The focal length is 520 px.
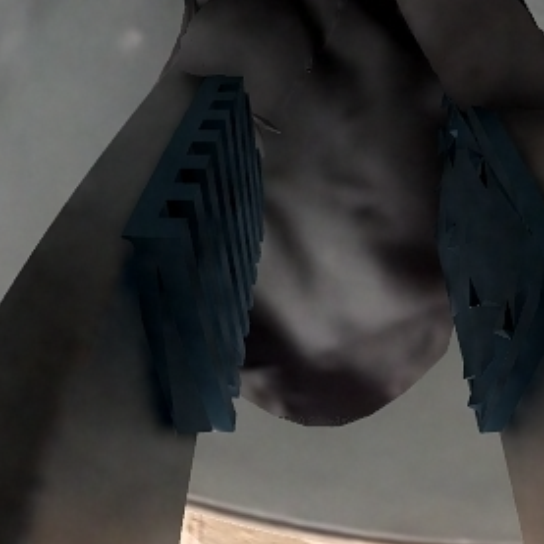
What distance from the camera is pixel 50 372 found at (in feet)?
0.08

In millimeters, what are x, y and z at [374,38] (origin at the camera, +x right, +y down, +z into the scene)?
(12, -27, 56)

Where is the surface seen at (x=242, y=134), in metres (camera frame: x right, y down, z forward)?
(-0.003, -0.014, 0.053)

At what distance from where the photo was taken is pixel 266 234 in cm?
7.2

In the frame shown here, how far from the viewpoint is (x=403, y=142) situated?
0.06m

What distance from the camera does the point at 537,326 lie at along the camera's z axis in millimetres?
32

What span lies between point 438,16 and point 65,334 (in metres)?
0.04

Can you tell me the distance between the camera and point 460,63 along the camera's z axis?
0.04 meters

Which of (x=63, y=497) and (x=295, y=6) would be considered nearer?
(x=63, y=497)

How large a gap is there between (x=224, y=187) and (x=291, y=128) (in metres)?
0.02

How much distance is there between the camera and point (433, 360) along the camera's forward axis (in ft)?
0.24

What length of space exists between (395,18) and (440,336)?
0.144ft

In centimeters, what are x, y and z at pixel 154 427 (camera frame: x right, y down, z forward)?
(-0.9, 1.1, 3.6)

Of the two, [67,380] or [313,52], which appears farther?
[313,52]

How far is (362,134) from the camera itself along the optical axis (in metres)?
0.06

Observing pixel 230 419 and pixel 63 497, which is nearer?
pixel 63 497

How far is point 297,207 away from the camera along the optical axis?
0.07 meters

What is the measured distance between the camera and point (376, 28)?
0.06m

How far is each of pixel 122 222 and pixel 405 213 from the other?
1.60 inches
